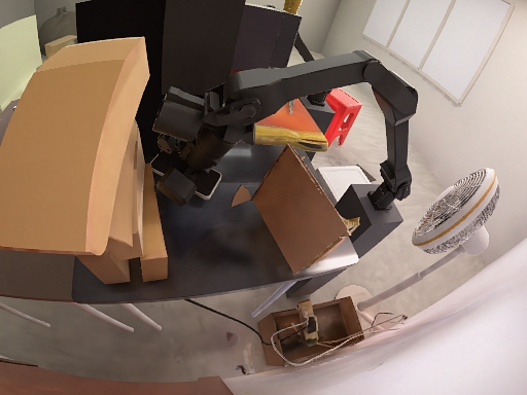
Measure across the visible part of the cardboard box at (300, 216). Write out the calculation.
Physical size ~ 17.2 cm
Edges: (264, 177), (332, 251)
Apparent size = sqrt((332 - 264)**2 + (251 - 177)**2) = 100 px
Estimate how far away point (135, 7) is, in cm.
24.8
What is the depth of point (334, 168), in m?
1.10
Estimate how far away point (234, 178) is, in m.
0.54
